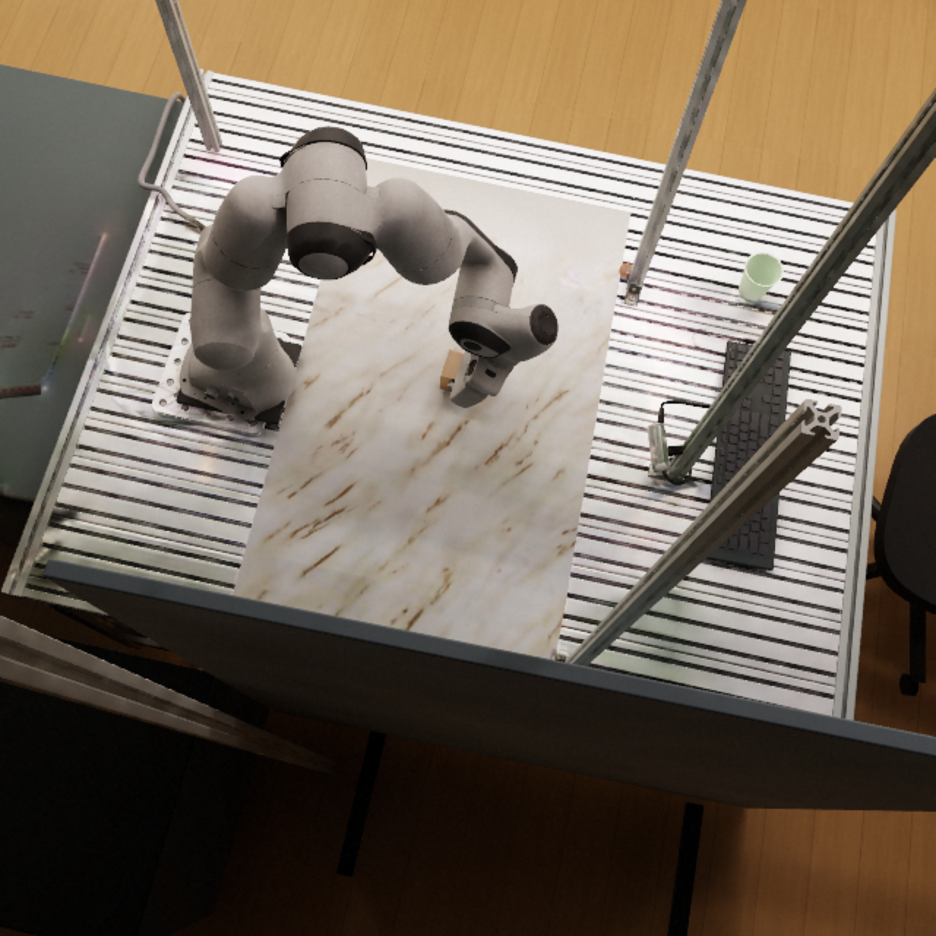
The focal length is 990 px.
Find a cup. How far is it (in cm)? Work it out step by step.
Location: (758, 269)
Endpoints: (740, 293), (776, 257)
Span in the image = √((776 − 740)² + (293 − 257)²) = 51 px
Physical span ≈ 10.1 cm
Depth = focal length × physical span / span in the image = 990 × 10.1 / 51 = 196.1 cm
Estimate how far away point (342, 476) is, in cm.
190.1
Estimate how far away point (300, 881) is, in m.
2.357
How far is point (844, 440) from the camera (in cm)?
196.3
